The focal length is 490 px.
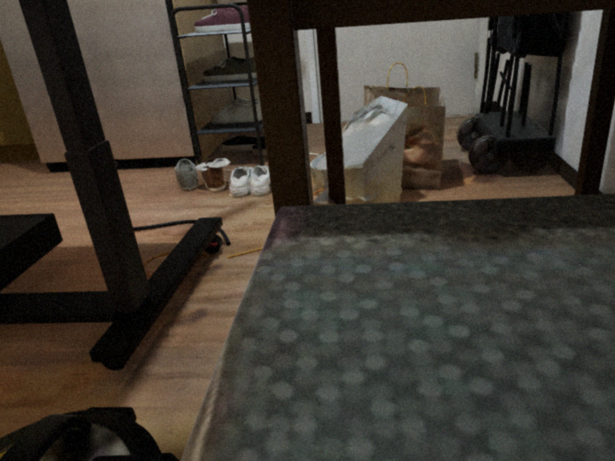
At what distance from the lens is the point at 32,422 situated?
3.191ft

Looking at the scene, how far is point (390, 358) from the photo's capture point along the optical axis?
1.050ft

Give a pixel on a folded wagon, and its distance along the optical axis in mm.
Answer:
(500, 129), 1966 mm

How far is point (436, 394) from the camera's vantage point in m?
0.288

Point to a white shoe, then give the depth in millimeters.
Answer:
(235, 182), 1954 millimeters

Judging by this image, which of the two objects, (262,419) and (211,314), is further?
(211,314)

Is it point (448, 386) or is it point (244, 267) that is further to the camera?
point (244, 267)

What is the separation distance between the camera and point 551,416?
0.866 feet

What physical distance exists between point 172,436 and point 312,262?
62.0cm

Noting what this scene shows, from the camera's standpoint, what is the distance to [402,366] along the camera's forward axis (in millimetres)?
312

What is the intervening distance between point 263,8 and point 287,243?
0.279m

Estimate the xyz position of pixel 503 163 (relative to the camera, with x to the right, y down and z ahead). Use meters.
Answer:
(0.780, -0.266, 1.915)

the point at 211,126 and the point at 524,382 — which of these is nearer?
the point at 524,382

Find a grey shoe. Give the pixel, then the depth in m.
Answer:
(186, 184), 2.069 m

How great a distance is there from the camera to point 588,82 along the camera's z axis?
1.605 meters

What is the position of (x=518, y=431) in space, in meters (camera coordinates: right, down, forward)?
(0.113, 0.108, 0.258)

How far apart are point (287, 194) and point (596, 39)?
4.631 feet

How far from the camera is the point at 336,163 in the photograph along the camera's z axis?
1.455 meters

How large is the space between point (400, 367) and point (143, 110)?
221.6 centimetres

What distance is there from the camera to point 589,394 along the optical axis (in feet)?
0.903

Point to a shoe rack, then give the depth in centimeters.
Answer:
(234, 126), 233.0 centimeters
